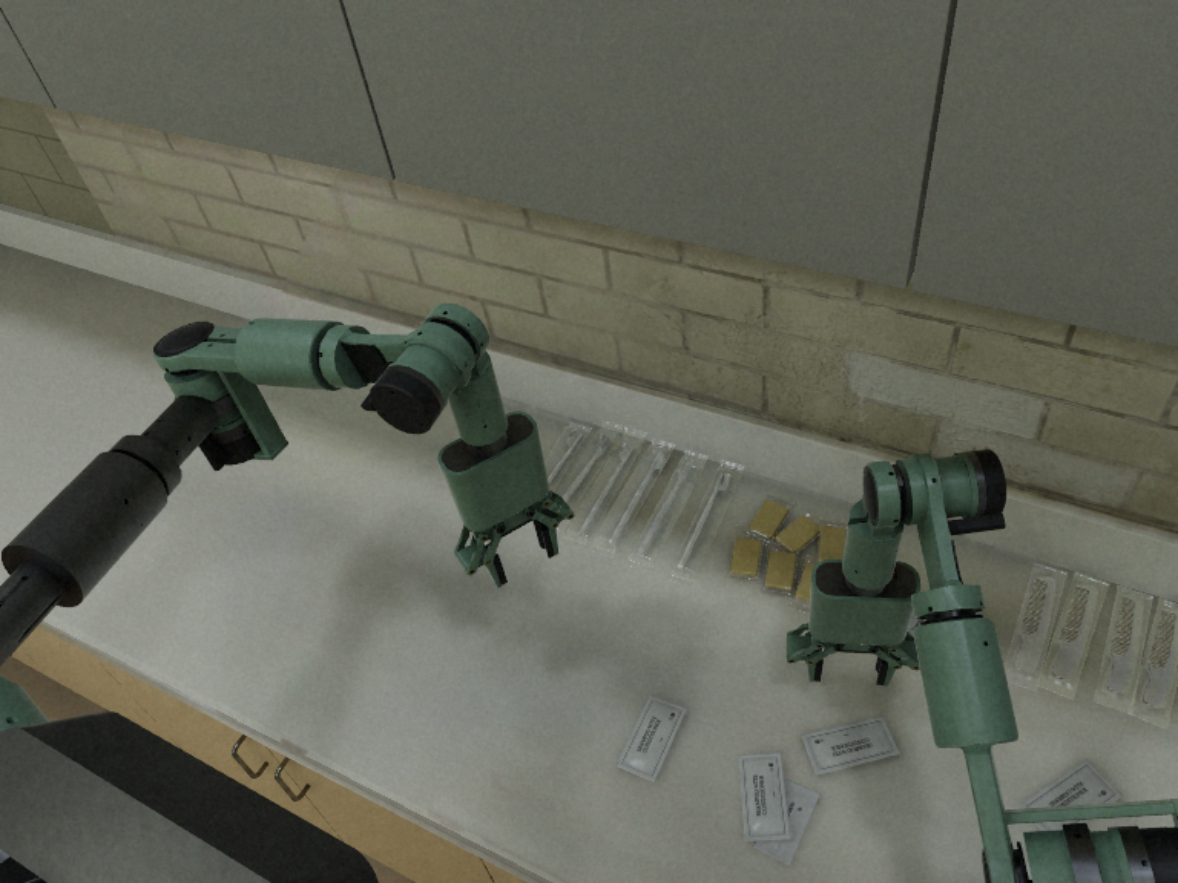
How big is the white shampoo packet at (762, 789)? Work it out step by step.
Physical size ≈ 9.0 cm
Edge pixels: (760, 754), (767, 839)
Size in pixels = √((767 - 760)² + (839 - 754)²) = 85 px
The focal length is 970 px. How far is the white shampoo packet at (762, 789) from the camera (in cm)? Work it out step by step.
Depth = focal length × physical size / size in pixels = 970 × 9.0 / 85 = 102.7 cm
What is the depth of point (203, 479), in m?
1.456
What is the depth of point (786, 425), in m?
1.262
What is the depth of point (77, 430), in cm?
156.3
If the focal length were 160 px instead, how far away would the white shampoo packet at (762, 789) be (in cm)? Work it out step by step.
Depth = focal length × physical size / size in pixels = 160 × 9.0 / 85 = 16.9 cm
